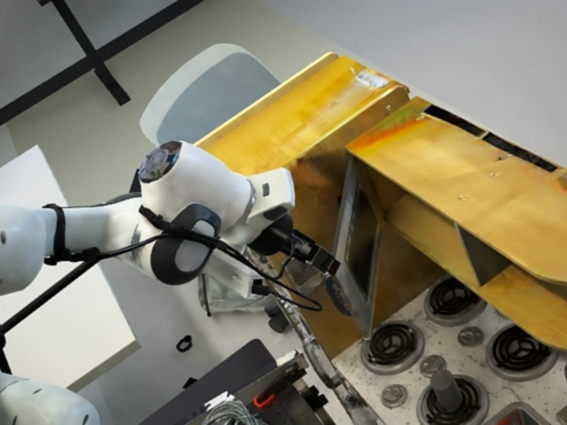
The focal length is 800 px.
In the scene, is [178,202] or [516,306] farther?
[516,306]

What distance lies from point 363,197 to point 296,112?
0.854ft

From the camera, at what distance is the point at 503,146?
4.219 feet

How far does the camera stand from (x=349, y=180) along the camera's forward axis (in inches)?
55.74

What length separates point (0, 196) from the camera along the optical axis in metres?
2.55

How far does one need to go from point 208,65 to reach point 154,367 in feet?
3.56

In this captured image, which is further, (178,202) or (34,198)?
(34,198)

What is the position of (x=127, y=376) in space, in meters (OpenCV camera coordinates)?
(-0.542, 0.570, 2.801)

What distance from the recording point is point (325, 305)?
5.295ft

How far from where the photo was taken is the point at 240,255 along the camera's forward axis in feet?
3.35

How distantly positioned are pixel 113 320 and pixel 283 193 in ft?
2.86

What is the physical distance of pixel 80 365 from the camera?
1736 millimetres

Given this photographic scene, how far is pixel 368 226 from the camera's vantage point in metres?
1.46

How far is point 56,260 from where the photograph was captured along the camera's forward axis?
1036 mm

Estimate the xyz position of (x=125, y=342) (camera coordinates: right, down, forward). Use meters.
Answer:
(-0.339, 0.278, 1.731)

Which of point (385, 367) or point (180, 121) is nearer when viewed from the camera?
point (385, 367)

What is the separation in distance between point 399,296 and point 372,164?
401mm
